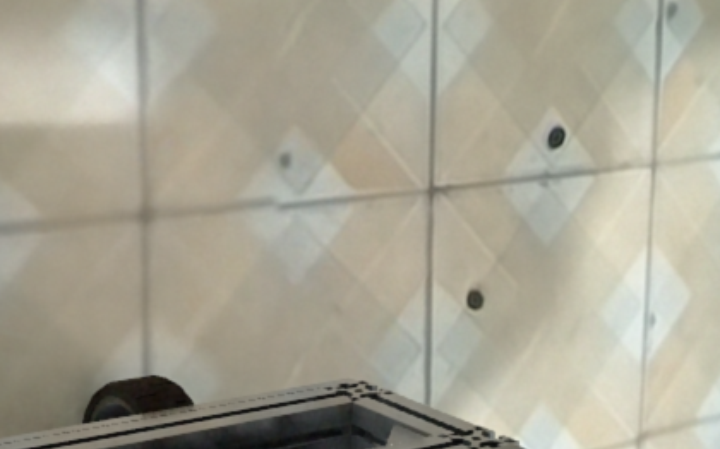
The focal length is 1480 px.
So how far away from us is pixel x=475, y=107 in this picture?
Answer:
Roughly 1.40 metres.
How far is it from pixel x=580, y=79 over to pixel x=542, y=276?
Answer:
Somewhere around 0.20 metres.
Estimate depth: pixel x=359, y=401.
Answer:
Approximately 1.02 metres.
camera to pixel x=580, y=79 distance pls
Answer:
Depth: 1.48 metres.
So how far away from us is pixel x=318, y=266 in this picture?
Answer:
Somewhere near 1.31 metres.
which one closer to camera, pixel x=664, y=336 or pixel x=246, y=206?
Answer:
Pixel x=246, y=206 is in front.
